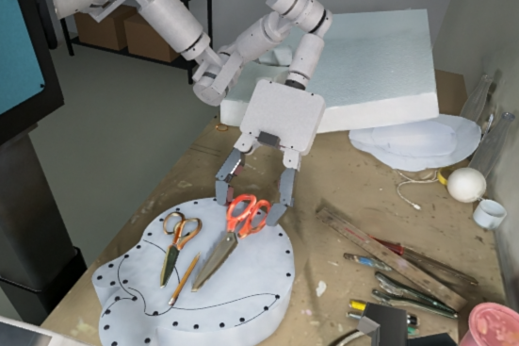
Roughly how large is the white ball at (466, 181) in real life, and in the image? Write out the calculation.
Physical size ≈ 9.7 cm
Edges: (466, 167), (466, 202)
Apparent size = 202 - 167 = 35 px
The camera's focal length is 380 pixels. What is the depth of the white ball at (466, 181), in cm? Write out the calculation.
Depth = focal length × physical size / apparent size = 380 × 9.7 / 35 = 105.3 cm
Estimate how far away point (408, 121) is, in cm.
109.0
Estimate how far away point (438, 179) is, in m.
1.157
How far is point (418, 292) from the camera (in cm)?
83.3
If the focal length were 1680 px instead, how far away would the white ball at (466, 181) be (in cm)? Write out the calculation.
Depth = focal length × physical size / apparent size = 1680 × 9.7 / 35 = 465.6 cm
